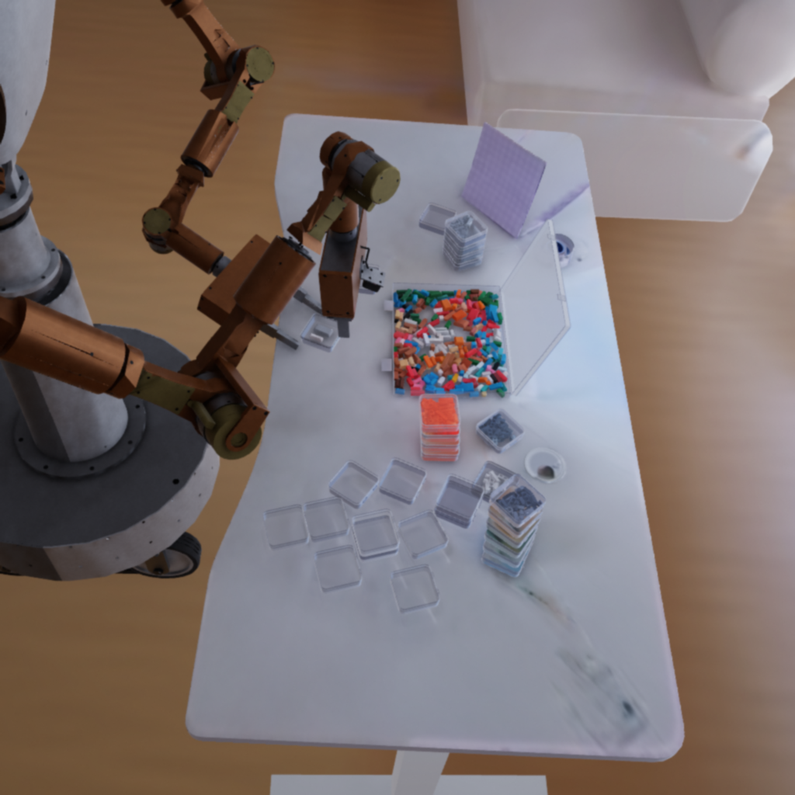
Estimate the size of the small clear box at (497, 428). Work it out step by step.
Physical size ≈ 5.7 cm
Opposite edges: (486, 417), (513, 444)
Size in pixels = √((513 - 486)² + (444 - 417)²) = 38 px
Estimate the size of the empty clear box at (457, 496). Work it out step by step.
Physical size ≈ 5.6 cm
Opposite edges: (440, 489), (478, 505)
Size in pixels = √((478 - 440)² + (505 - 489)²) = 41 px
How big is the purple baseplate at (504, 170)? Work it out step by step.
Physical size ≈ 14.9 cm
Opposite edges: (486, 216), (516, 142)
Size in pixels = √((516 - 486)² + (216 - 142)²) = 80 px
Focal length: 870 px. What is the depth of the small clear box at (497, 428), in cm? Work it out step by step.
Distance = focal length · physical size / size in pixels = 870 · 5.7 / 38 = 130.5 cm
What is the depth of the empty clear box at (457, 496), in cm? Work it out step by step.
Distance = focal length · physical size / size in pixels = 870 · 5.6 / 41 = 118.8 cm
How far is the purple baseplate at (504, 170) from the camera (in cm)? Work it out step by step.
Distance = focal length · physical size / size in pixels = 870 · 14.9 / 80 = 162.0 cm
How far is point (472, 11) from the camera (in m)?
2.80
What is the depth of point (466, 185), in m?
1.60
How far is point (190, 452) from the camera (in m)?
1.71
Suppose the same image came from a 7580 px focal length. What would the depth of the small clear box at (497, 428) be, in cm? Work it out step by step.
Distance = focal length · physical size / size in pixels = 7580 · 5.7 / 38 = 1137.0 cm
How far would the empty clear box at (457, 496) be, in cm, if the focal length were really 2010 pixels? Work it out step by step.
Distance = focal length · physical size / size in pixels = 2010 · 5.6 / 41 = 274.5 cm
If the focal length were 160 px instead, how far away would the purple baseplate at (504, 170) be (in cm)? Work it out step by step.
Distance = focal length · physical size / size in pixels = 160 · 14.9 / 80 = 29.8 cm
